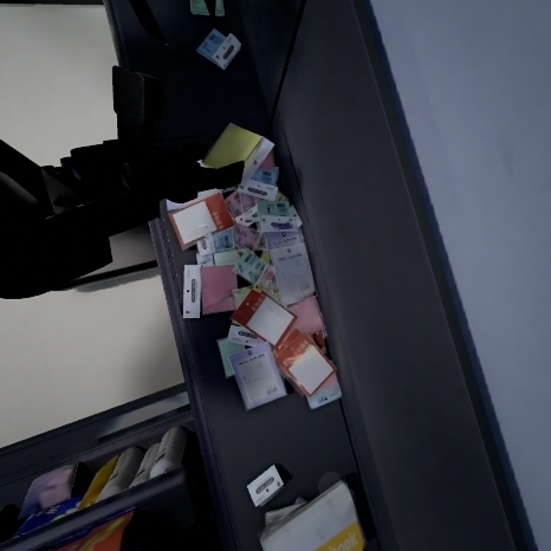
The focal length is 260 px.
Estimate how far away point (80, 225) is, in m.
0.234
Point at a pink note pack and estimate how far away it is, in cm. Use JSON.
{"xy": [308, 315], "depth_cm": 61.0}
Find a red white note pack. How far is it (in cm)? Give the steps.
Position in the image: (277, 318)
Endpoints: (242, 300), (288, 333)
Apparent span = sqrt((288 - 242)^2 + (333 - 300)^2) = 57 px
Actual span: about 12.7 cm
Distance from the camera = focal length * actual span / apparent span = 260 * 12.7 / 57 = 57.9 cm
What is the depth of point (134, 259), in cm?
123.8
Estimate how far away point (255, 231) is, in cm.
59.7
